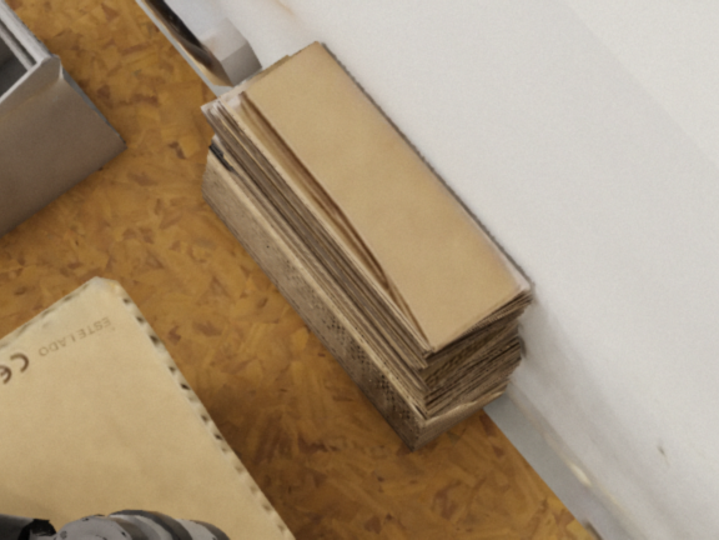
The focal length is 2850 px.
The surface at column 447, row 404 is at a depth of 1.9 m.
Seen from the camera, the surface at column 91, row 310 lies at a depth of 1.8 m.
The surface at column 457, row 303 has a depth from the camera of 1.8 m.
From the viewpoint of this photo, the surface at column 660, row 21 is 1.4 m away.
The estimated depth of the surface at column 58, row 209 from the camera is 2.1 m.
